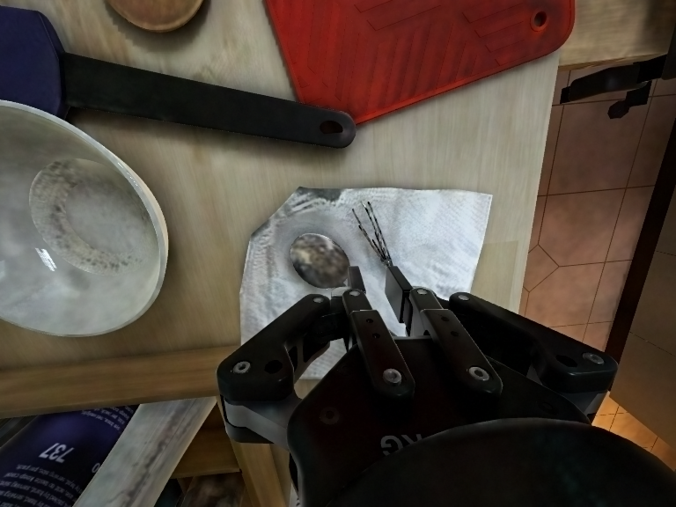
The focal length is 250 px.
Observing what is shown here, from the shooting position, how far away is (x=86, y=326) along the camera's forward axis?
176 mm

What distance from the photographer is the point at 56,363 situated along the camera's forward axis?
0.243 m

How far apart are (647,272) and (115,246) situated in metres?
1.934

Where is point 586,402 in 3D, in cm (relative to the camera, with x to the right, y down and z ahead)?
(7.8, 4.7, 7.9)

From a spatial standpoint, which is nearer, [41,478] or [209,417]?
[41,478]

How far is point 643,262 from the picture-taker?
120.8cm

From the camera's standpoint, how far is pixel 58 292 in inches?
7.35

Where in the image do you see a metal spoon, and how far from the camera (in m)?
(310,250), 0.200 m

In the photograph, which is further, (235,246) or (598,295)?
(598,295)

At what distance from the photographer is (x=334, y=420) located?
0.065 meters

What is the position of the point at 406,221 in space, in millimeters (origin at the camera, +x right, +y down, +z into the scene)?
(56, -26, 207)

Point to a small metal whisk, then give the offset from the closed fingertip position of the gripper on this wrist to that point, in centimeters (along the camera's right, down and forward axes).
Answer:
(385, 262), offset (1.6, -0.9, 3.6)

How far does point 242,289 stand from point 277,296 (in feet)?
0.103

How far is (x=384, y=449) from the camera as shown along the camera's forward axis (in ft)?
0.193

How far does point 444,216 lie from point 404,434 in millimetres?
179

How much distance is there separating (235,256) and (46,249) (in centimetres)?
13.6

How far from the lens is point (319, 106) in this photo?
17.7 centimetres

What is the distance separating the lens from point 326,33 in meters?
0.163

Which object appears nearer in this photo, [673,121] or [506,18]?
[506,18]
